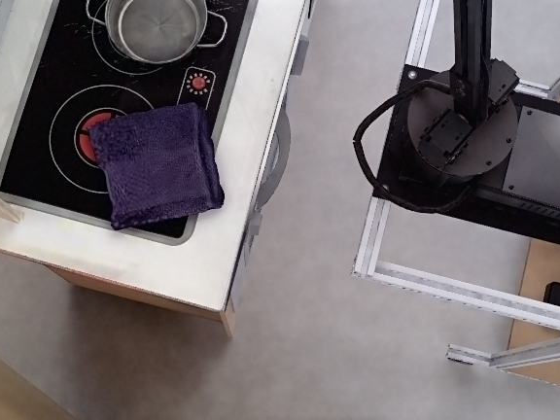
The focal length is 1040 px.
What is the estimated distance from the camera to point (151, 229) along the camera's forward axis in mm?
991

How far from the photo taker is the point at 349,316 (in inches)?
65.50

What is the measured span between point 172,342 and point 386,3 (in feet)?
2.20

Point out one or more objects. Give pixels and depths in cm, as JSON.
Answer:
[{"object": "purple fabric", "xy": [135, 160], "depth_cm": 99.0}, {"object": "silver metal pot", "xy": [160, 44], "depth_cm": 102.4}]

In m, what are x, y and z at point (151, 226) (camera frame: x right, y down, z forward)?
(-0.122, 0.015, 0.991)

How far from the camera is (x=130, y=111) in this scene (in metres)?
1.01

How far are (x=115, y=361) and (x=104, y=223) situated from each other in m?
0.70

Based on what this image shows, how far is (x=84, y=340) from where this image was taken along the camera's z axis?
164.7 cm

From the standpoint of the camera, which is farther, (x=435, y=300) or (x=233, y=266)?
(x=435, y=300)

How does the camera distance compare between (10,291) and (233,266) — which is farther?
(10,291)

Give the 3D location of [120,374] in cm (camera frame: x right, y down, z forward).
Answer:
(-25.1, 25.9, 163.8)

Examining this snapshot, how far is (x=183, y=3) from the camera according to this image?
1.03 m

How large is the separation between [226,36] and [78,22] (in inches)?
5.75

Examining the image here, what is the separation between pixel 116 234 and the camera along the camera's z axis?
3.258 feet

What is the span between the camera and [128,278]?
98.5 cm

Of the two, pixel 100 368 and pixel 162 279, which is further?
pixel 100 368

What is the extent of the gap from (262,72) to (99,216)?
0.698ft

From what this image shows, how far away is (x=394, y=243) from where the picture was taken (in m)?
1.69
